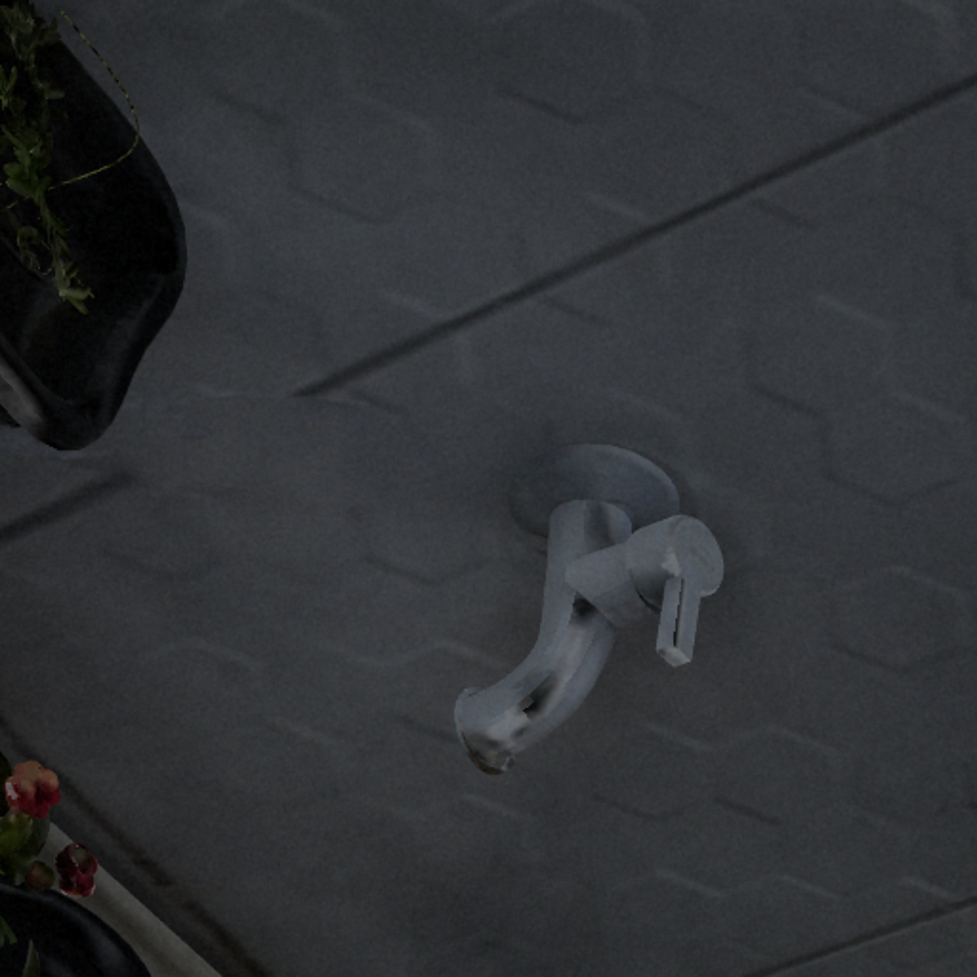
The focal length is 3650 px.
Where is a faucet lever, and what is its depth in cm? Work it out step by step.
Location: (668, 558)
Edges: (648, 600), (723, 573)
Size in the image = sqrt((723 - 648)**2 + (600 - 573)**2) = 80 px
Actual size ~ 2.5 cm
Distance from the camera = focal length * actual size / size in the image = 3650 * 2.5 / 80 = 114.1 cm
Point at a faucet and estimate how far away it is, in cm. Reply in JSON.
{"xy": [558, 510], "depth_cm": 117.5}
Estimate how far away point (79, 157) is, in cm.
103.6
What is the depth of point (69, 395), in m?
0.99
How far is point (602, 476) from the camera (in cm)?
116.7
